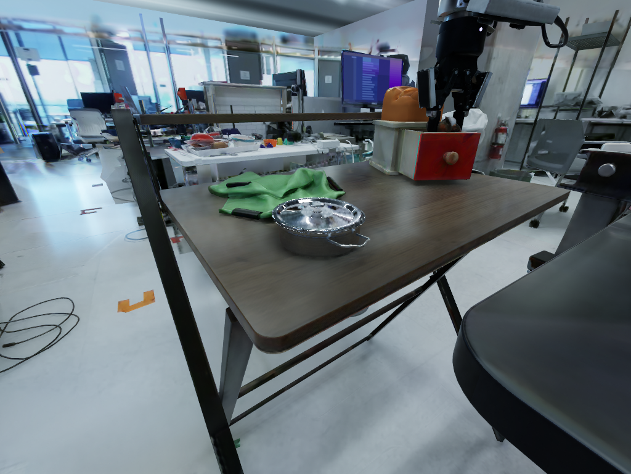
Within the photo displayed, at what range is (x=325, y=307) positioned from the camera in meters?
0.20

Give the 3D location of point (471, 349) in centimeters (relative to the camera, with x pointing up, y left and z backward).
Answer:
(-3.6, -5.0, -8.6)

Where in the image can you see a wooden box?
(421,155)

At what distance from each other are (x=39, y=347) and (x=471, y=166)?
1564mm

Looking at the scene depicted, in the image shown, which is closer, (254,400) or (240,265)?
(240,265)

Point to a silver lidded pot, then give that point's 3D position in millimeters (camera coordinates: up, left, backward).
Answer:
(292, 213), at (26, 25, -299)

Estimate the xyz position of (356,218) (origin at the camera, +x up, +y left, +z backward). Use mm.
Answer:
(20, -43, -285)

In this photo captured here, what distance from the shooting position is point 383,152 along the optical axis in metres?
0.65

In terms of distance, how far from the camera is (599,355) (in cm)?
8.4

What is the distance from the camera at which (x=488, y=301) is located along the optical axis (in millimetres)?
108

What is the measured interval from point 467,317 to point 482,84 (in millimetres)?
560

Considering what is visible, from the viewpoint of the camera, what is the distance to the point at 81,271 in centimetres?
153.5

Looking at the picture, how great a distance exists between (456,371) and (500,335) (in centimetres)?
1.9

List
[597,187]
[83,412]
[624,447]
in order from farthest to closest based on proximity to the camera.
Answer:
[83,412], [597,187], [624,447]

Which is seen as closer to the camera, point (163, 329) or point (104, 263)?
point (163, 329)

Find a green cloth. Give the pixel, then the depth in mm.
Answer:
[244, 192], 433 mm

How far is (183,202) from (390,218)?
32.1 centimetres

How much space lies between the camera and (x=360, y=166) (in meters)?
0.71

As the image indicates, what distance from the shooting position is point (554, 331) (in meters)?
0.09

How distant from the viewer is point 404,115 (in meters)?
0.58
